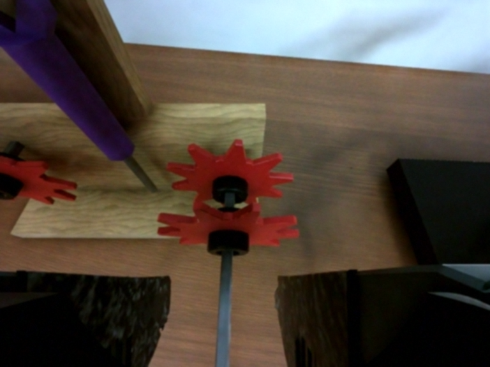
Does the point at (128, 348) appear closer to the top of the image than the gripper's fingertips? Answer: No.
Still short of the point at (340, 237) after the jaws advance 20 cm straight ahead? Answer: no
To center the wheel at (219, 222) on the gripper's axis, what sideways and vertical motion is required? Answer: It's 0.4 cm left and 2.6 cm up.
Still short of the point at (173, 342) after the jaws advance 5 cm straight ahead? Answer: yes
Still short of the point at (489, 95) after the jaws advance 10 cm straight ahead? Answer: yes
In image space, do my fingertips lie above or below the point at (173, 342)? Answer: The fingertips appear above the point at (173, 342) in the frame.
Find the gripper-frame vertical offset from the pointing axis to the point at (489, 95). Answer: It's 17.9 cm up in the gripper's frame.
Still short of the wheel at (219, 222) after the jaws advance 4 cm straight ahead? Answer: no
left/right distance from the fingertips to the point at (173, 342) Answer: 4.5 cm left, roughly.
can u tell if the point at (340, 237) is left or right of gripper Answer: The answer is right.
